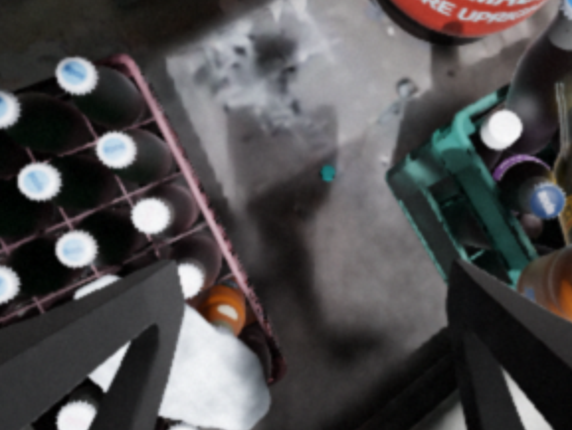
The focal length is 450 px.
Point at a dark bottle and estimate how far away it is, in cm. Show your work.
Location: (107, 90)
Edge pixels: (83, 112), (122, 73)
Apparent size = sqrt((122 - 83)**2 + (112 - 73)**2) = 55 px
True size ~ 5.1 cm
Depth = focal length * true size / apparent size = 450 * 5.1 / 55 = 41.7 cm
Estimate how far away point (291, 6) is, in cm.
67.0
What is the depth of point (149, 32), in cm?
63.1
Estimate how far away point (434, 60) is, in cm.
69.8
